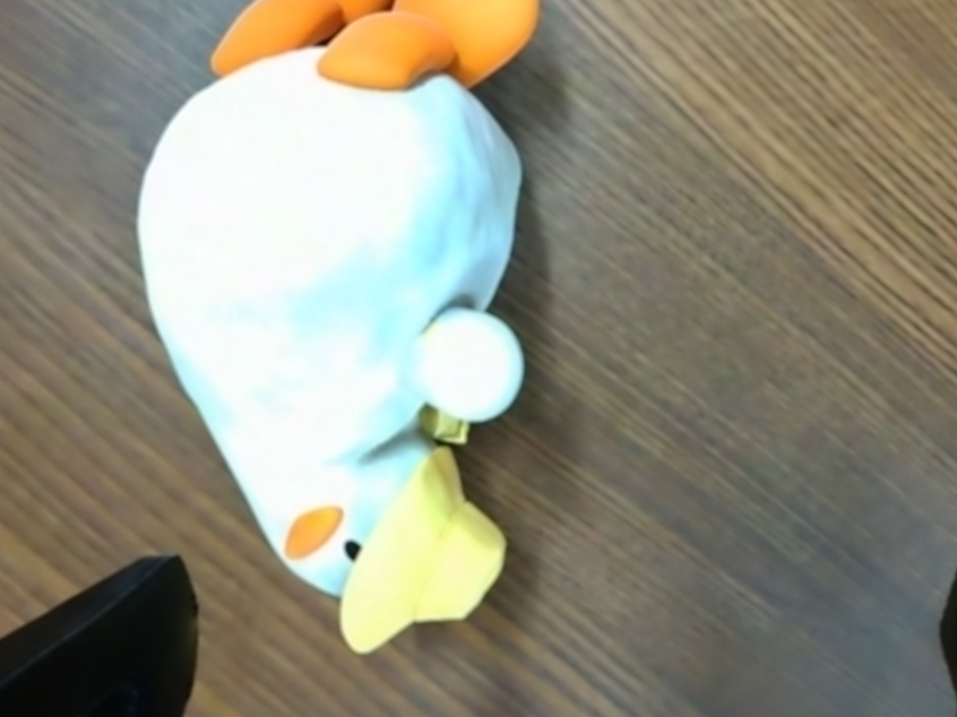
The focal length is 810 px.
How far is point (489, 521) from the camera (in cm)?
19.5
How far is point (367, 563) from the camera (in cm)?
17.4
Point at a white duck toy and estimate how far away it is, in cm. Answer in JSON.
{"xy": [345, 173], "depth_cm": 13.6}
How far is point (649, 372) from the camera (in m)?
0.221
